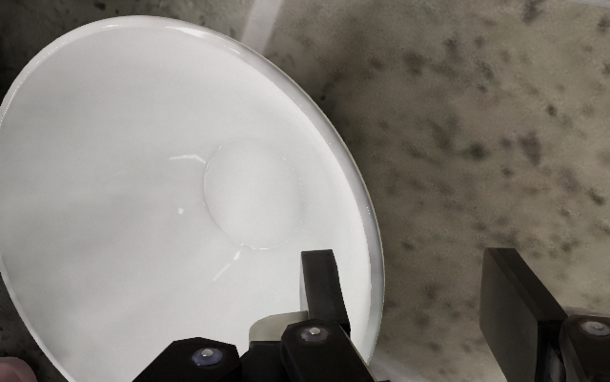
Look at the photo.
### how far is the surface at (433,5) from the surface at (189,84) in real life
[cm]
approx. 8 cm

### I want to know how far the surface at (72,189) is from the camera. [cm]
approx. 23 cm

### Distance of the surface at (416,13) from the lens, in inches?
approx. 8 in

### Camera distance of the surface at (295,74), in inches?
approx. 9 in

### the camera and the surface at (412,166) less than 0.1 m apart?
no

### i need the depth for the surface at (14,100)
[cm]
approx. 20 cm

